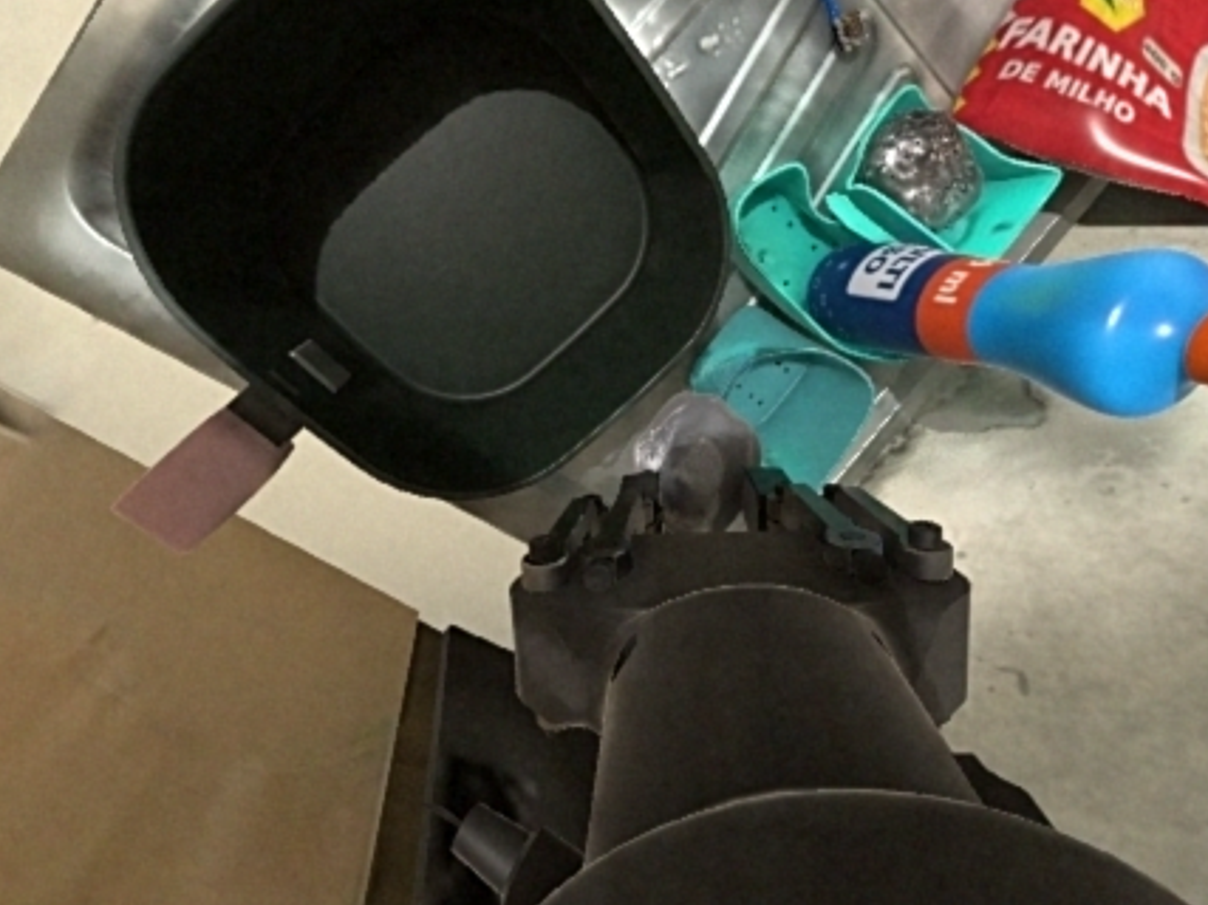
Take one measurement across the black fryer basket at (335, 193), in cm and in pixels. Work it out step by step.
True size ≈ 23.8 cm
Edge pixels: (127, 246), (701, 141)
Size in the image = √((701 − 127)² + (246 − 141)²) = 584 px
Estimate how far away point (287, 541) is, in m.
1.23
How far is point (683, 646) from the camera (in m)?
0.08
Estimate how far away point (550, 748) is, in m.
1.25
